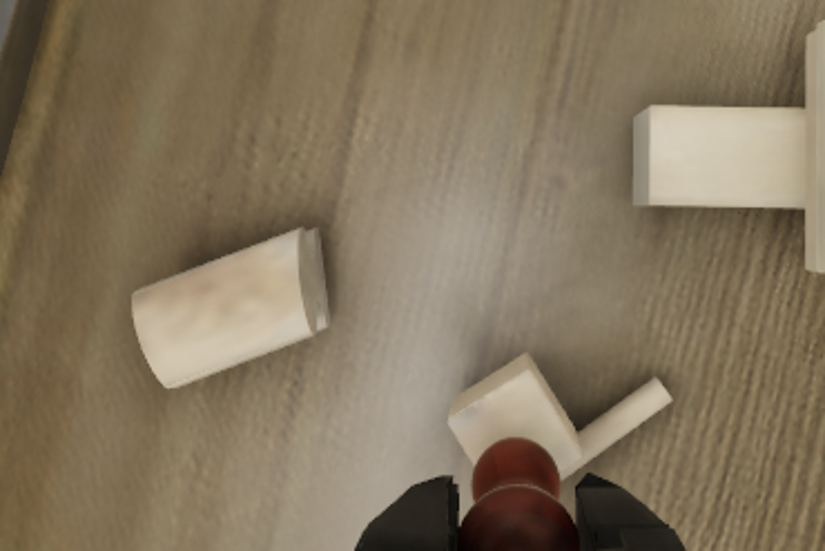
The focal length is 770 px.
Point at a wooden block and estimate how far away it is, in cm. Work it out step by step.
Location: (748, 172)
Edges: (633, 155), (804, 158)
Size in the image = √((804 - 633)² + (158 - 155)²) = 171 px
True size ≈ 5.0 cm
Distance = focal length · true size / size in the image = 770 · 5.0 / 171 = 22.5 cm
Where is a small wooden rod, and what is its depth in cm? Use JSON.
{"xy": [618, 422], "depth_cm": 24.1}
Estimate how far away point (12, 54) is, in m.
0.264
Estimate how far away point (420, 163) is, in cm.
25.5
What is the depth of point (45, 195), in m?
0.255
